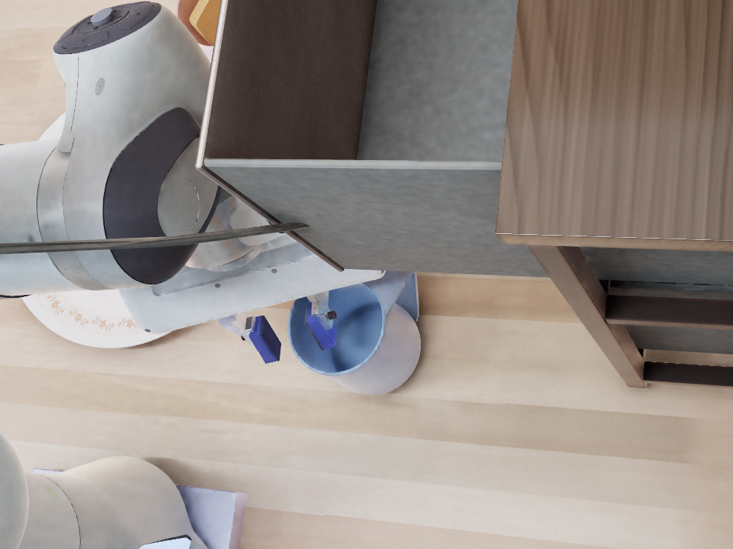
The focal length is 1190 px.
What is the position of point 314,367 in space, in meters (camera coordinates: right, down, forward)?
(-0.040, 0.071, 0.896)

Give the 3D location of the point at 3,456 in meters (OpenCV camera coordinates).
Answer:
(-0.202, 0.101, 0.657)

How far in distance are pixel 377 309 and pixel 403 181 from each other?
0.46m

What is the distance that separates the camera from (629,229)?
46.4 cm

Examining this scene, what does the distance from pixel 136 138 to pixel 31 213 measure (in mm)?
75

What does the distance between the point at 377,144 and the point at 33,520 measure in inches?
13.38

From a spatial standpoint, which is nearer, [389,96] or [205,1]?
[389,96]

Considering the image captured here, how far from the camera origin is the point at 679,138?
1.531ft

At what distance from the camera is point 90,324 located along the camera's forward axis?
1067mm

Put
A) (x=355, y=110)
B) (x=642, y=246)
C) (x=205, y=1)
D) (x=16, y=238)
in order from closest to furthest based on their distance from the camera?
(x=642, y=246) → (x=16, y=238) → (x=355, y=110) → (x=205, y=1)

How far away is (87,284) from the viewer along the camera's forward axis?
70.7cm

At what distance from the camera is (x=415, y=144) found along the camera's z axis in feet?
2.44

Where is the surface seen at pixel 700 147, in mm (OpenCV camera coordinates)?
(130, -50, 463)

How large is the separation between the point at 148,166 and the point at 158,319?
0.23 m

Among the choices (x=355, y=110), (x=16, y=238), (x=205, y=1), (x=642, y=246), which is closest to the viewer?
(x=642, y=246)

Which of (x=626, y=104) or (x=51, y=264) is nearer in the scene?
(x=626, y=104)

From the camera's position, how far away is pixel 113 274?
2.262 ft

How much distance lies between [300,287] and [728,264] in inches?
13.17

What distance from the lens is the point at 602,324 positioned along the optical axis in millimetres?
693

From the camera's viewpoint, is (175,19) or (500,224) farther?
(175,19)

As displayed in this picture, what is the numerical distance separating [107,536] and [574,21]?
0.56m

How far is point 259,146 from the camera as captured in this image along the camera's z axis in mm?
617

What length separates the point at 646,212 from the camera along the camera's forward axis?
0.46m
